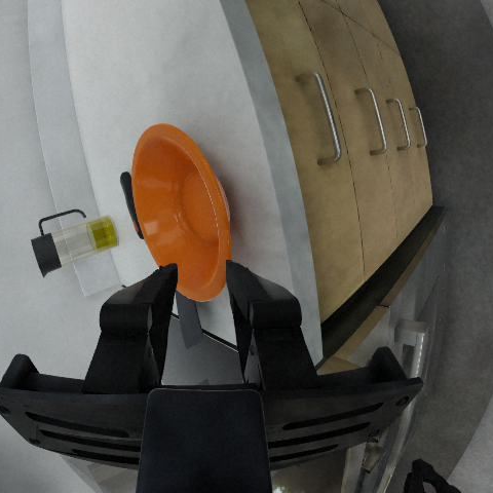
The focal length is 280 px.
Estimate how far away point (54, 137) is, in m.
0.597
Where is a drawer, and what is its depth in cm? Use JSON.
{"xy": [395, 61], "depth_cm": 49.7}
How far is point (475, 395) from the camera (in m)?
0.644
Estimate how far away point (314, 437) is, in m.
0.078
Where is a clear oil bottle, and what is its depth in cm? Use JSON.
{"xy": [97, 232], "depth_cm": 55.0}
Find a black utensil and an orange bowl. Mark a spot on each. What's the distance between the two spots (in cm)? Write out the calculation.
Black utensil: pixel (193, 339), depth ≈ 33.1 cm
Orange bowl: pixel (180, 213), depth ≈ 31.6 cm
Difference in the image plane ≈ 15.2 cm
Depth difference = 33.1 - 31.6 = 1.5 cm
Straight-line distance = √(difference in the image plane² + depth difference²) = √(15.2² + 1.5²) = 15.3 cm
